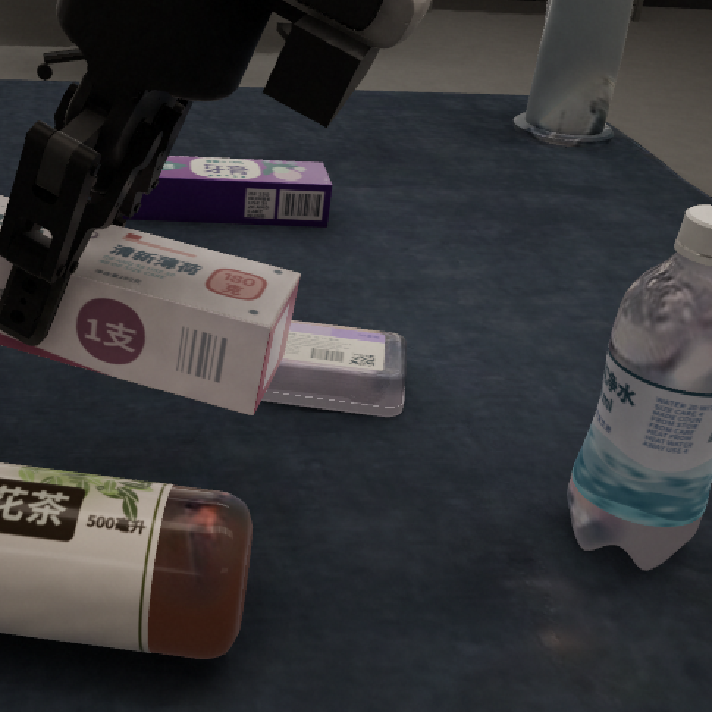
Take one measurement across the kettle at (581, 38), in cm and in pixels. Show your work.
Real size ≈ 7.9 cm
Edges: (543, 33), (623, 45)
Size in the image = √((623 − 543)² + (45 − 33)²) = 81 px
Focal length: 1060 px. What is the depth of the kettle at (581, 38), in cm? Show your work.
Depth = focal length × real size ÷ size in the image = 1060 × 7.9 ÷ 81 = 103.4 cm
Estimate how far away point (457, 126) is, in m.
1.111
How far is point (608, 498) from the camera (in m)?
0.478
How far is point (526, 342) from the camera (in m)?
0.689
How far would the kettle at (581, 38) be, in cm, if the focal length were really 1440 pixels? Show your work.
Depth = focal length × real size ÷ size in the image = 1440 × 7.9 ÷ 81 = 140.4 cm
